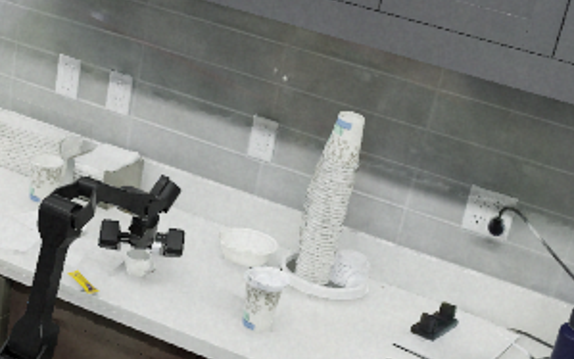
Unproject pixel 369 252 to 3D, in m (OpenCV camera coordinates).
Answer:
(0.212, 0.187, 2.494)

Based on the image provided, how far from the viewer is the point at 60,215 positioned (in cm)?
177.0

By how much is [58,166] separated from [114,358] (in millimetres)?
570

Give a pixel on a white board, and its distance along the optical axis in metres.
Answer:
(450, 342), 2.239 metres

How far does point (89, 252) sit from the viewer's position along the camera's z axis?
7.597ft

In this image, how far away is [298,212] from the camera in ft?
8.397

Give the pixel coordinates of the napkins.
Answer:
(108, 162)

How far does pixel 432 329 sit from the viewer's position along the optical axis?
2225 mm

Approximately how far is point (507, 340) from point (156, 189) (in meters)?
0.911

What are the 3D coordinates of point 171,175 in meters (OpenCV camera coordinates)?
(-0.315, -0.010, 2.673)

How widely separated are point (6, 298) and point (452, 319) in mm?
1042

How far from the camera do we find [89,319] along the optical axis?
217.3 centimetres

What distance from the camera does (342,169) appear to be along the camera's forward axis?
2266 mm

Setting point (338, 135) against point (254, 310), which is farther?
point (338, 135)

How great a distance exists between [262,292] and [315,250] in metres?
0.295

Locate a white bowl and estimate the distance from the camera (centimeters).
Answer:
(260, 252), 249.8 centimeters

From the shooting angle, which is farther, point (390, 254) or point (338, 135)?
point (390, 254)

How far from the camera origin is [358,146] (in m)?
2.261

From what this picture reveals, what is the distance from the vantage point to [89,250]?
232.1 cm
